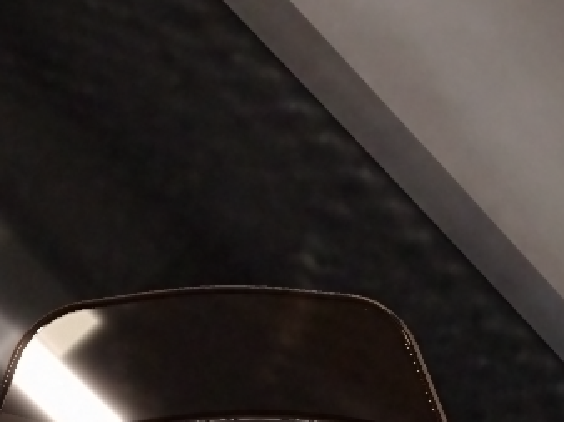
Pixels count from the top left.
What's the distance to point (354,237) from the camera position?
~0.110 meters
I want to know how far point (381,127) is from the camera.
~0.113 meters
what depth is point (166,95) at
~0.108 meters
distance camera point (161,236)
~0.105 meters
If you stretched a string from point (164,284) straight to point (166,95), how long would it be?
~0.021 meters
